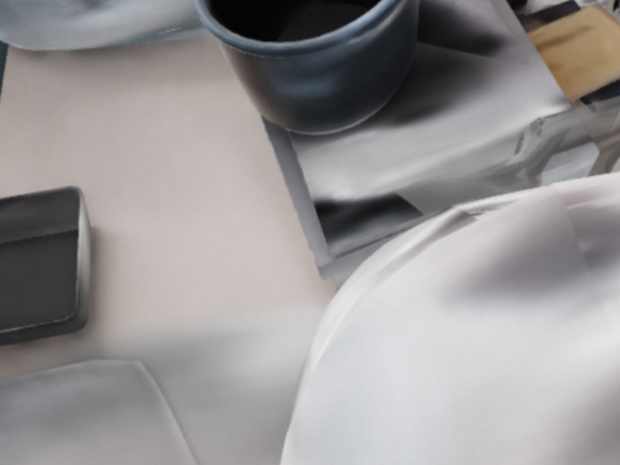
**Depth reading at the spot at (398, 328)? (Unit: inches) Number only.**
7

**Now find how far the spot at (398, 328) is from the spot at (478, 147). (Unit: inches) Number only.**
10

**I'm checking: the spot at (478, 147) further than 33 inches from the camera?**
No

**Which is closer: the spot at (164, 439), the spot at (326, 70)?**
spot at (326, 70)

**Q: distance between the spot at (363, 207) and the spot at (164, 439)? (Unit: inches) Number only.**
9

**What is the distance between the camera and the spot at (105, 1)? (Unit: inches) Number only.**
23

